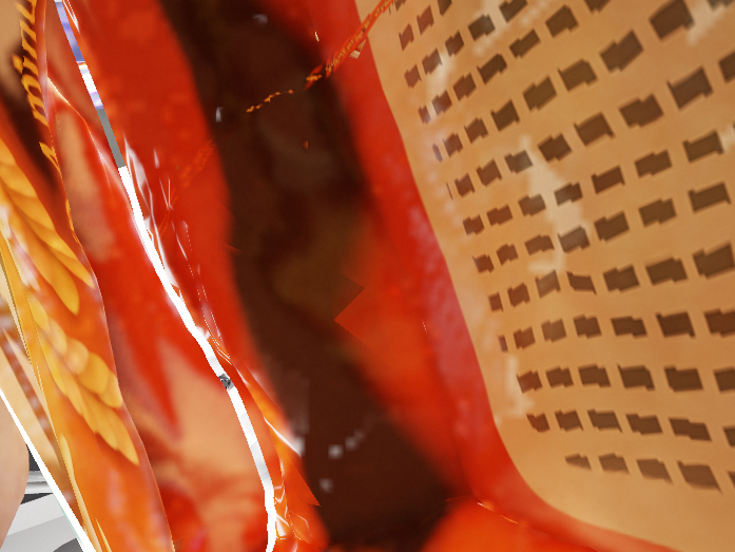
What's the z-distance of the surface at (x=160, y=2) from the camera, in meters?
0.117 meters
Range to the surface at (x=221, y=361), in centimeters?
11.5 centimeters
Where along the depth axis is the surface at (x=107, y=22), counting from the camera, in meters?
0.122 meters
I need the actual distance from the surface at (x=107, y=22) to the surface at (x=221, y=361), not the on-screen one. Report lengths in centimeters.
5.1 centimeters
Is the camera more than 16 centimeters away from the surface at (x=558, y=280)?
no
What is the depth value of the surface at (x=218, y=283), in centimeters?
11.3 centimeters
